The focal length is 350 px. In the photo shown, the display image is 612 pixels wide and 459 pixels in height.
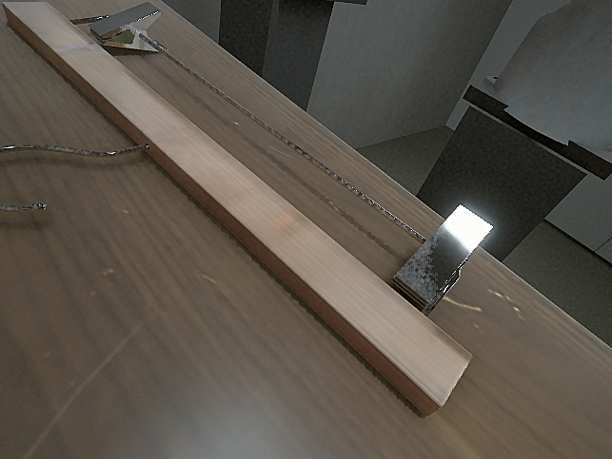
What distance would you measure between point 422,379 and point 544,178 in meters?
0.348

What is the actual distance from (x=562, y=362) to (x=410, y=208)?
10.9 cm

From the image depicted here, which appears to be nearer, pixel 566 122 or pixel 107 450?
pixel 107 450

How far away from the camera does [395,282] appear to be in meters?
0.153

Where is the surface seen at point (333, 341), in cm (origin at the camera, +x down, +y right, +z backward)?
(4.4, 1.1, -13.3)

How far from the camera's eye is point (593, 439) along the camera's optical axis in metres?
0.129

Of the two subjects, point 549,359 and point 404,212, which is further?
point 404,212

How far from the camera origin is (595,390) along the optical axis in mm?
147

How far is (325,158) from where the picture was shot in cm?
23.1

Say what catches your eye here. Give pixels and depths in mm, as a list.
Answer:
- wooden hanger [182,149]: 177 mm

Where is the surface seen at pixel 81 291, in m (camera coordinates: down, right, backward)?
(0.022, -0.079, -0.124)

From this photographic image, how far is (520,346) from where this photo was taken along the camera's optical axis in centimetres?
15.4

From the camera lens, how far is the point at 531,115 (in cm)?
36.1

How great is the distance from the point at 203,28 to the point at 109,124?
3.526 ft

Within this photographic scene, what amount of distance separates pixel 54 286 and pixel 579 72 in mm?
438

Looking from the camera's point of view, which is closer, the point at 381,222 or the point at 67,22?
the point at 381,222

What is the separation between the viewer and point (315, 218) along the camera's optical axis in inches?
7.26

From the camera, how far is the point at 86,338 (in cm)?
11.2
